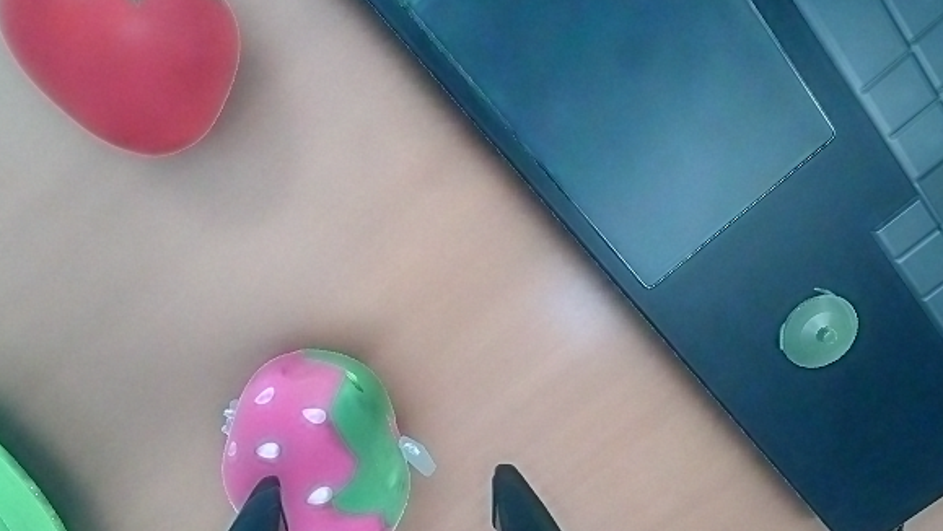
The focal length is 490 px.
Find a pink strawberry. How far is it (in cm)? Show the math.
Location: (337, 486)
Endpoints: (244, 387), (397, 525)
Span in pixels = √((397 − 244)² + (525 − 387)²) = 206 px
True span ≈ 6.9 cm
Distance from the camera = focal length × true span / span in pixels = 490 × 6.9 / 206 = 16.4 cm
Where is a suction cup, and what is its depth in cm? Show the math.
Location: (828, 329)
Endpoints: (791, 360), (847, 301)
Span in pixels = √((847 − 791)² + (360 − 301)²) = 81 px
True span ≈ 2.8 cm
Distance from the camera = focal length × true span / span in pixels = 490 × 2.8 / 81 = 16.9 cm
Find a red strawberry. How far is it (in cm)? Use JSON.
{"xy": [150, 39], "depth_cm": 11.6}
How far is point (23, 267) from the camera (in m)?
0.175
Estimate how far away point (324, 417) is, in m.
0.156
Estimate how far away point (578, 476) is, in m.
0.209
